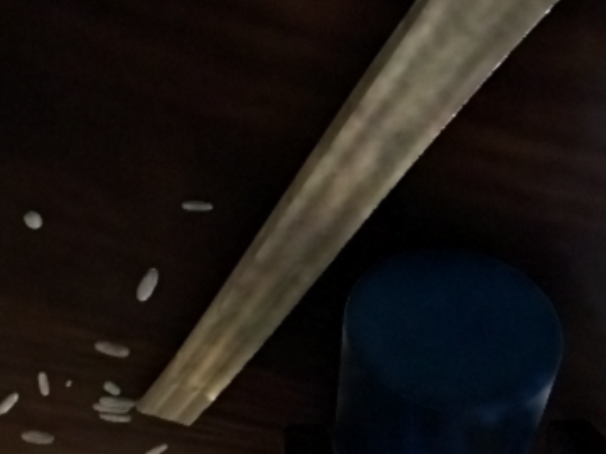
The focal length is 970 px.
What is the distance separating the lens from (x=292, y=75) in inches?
4.81

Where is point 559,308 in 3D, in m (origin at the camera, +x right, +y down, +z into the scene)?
(0.041, 0.013, 0.157)

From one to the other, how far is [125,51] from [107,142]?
0.015 meters

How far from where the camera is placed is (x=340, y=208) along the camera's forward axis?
0.431ft

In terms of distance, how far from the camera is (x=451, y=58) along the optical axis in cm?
11.5

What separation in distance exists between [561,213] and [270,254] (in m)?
0.042

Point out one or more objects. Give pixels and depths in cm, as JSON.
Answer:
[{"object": "blue cylinder", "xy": [466, 373], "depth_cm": 12.8}]

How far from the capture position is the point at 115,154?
13.0cm

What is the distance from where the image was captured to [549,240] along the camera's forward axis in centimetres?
14.6

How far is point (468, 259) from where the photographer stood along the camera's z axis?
0.468 feet

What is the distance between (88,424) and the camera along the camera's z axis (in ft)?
0.576

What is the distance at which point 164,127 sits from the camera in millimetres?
127

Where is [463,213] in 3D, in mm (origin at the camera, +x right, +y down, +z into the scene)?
(23, -2, 141)
